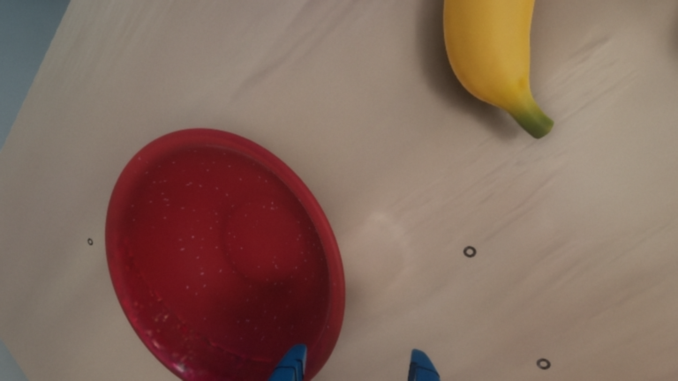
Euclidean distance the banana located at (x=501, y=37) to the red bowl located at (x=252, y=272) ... 21.2cm
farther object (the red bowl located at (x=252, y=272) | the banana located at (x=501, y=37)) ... the red bowl
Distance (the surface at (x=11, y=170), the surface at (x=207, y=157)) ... 28.7cm
